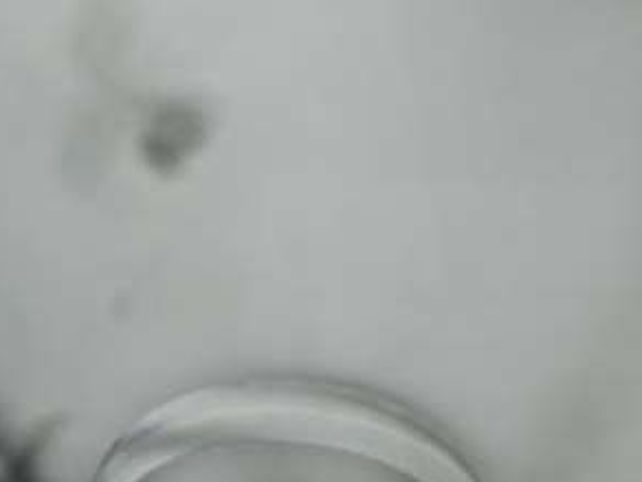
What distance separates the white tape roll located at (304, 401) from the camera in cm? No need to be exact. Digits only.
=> 6
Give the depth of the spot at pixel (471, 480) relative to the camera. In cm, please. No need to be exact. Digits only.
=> 7
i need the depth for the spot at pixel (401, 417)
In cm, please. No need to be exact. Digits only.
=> 7
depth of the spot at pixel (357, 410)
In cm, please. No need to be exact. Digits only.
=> 6
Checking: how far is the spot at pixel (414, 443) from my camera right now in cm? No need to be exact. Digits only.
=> 6
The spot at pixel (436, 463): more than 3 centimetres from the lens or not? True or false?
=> True.
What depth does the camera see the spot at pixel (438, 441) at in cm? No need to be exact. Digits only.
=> 7
